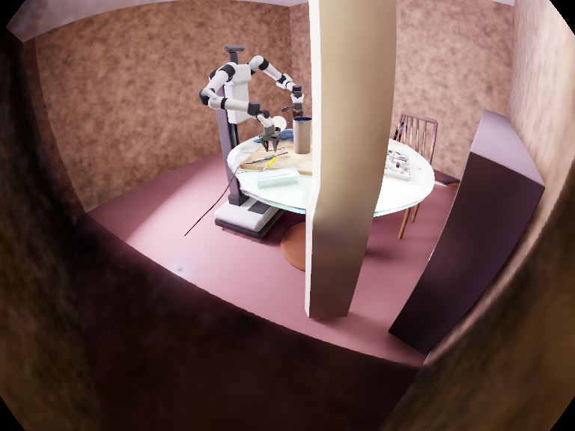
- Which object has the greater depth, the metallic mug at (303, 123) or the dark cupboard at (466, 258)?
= metallic mug
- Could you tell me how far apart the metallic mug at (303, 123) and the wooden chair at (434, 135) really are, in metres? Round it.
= 1.1
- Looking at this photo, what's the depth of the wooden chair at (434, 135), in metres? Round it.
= 1.5
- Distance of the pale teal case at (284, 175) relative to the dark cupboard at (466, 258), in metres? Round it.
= 0.8
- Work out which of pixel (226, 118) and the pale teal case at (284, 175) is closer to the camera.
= pale teal case at (284, 175)
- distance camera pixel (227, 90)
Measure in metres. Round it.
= 1.4
